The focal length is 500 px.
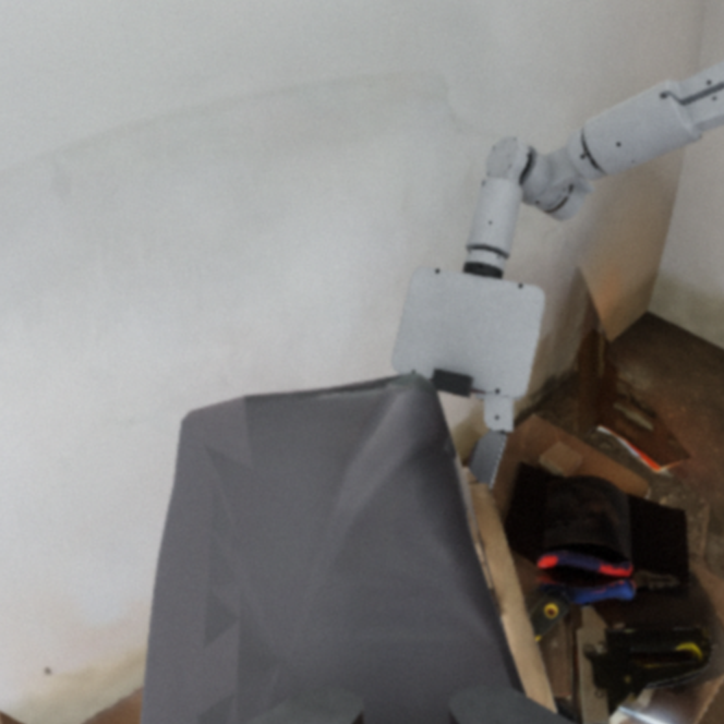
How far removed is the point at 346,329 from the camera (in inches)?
45.30

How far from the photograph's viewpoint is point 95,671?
1.056 metres

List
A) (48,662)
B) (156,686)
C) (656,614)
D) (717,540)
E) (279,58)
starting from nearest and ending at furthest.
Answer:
(156,686) < (656,614) < (279,58) < (48,662) < (717,540)

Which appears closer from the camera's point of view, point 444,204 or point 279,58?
point 279,58

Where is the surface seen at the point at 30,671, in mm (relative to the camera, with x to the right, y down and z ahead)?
(-876, 756, 903)

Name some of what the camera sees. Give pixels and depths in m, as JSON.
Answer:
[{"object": "black staple gun", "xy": [608, 654], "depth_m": 0.379}, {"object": "brown board", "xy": [586, 427], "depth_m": 1.874}]

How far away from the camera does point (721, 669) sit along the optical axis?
35.5cm

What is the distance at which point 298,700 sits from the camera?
0.368 ft

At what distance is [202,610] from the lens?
0.207 m

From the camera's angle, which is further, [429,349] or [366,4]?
[366,4]

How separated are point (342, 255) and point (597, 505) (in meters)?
0.728

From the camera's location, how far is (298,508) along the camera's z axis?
0.244 meters

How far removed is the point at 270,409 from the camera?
1.020 ft

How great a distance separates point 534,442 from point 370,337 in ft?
1.980

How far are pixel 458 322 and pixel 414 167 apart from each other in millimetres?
642

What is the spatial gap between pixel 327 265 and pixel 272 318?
161 millimetres

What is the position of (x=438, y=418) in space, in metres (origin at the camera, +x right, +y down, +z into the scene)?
(0.048, 0.035, 0.309)

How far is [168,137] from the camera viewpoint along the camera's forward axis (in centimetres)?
70.0
